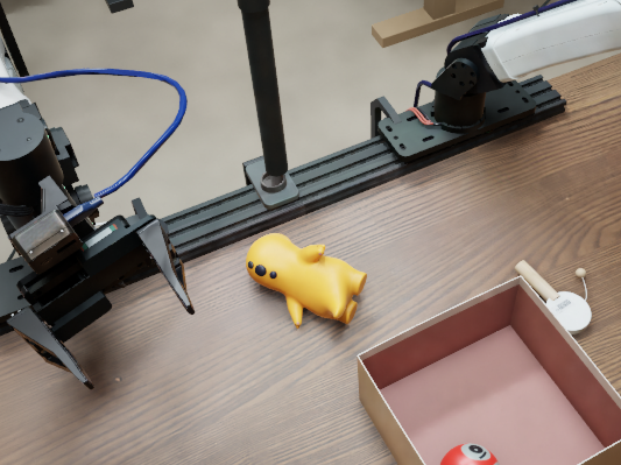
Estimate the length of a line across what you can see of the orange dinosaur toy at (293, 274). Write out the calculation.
Real span ≈ 13.6 cm
Endpoints: (251, 246), (354, 316)
Apparent span = √((354 - 251)² + (316 - 246)²) = 125 px
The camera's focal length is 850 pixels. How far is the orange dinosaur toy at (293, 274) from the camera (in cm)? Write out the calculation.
Depth = focal length × real span / apparent span = 850 × 13.6 / 125 = 92.5 cm
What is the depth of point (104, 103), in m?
2.27
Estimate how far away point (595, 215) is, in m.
1.02
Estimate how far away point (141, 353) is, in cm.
91.2
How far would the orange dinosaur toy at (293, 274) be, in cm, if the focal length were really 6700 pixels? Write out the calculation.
Depth = focal length × real span / apparent span = 6700 × 13.6 / 125 = 729.0 cm
